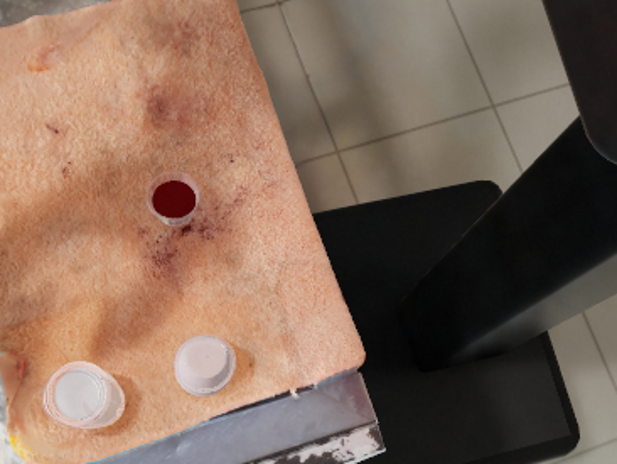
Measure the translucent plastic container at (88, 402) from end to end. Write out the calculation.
Physical span ≈ 4.7 cm
Edges: (74, 364), (74, 428)
Span in the image = 428 - 364 = 64 px
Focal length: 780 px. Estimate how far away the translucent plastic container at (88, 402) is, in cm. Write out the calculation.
Distance = focal length * physical span / span in the image = 780 * 4.7 / 64 = 57.3 cm
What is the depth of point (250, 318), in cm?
64.3
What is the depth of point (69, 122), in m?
0.664
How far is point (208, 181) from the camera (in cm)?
66.6
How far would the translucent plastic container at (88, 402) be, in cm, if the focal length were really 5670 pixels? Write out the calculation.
Distance = focal length * physical span / span in the image = 5670 * 4.7 / 64 = 416.4 cm
